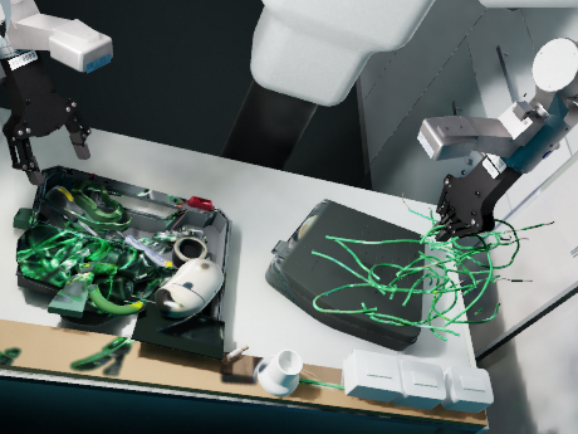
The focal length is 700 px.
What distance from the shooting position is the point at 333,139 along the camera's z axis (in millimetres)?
2506

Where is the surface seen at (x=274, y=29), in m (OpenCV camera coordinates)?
(-0.023, -0.299, 1.109)

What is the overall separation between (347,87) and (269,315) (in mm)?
411

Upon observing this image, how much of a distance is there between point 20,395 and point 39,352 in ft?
0.614

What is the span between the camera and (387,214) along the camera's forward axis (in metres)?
1.306

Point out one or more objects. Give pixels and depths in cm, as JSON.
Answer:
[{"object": "beige ring", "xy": [186, 242], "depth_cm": 107.6}, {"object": "brown board", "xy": [375, 394], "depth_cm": 102.5}]

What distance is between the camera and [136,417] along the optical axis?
113.2 centimetres

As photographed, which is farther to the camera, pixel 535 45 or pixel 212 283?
pixel 535 45

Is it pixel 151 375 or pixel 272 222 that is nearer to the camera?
pixel 151 375

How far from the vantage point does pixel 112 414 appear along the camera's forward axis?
1.120m

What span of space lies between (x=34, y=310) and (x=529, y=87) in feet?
3.762

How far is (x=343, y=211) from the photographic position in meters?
1.195

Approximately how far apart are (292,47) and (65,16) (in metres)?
1.529

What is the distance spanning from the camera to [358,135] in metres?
2.568

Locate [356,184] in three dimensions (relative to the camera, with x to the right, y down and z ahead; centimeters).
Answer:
(23.4, -11.3, 241.1)

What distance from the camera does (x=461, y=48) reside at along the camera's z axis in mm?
1887

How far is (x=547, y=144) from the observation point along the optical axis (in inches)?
31.04
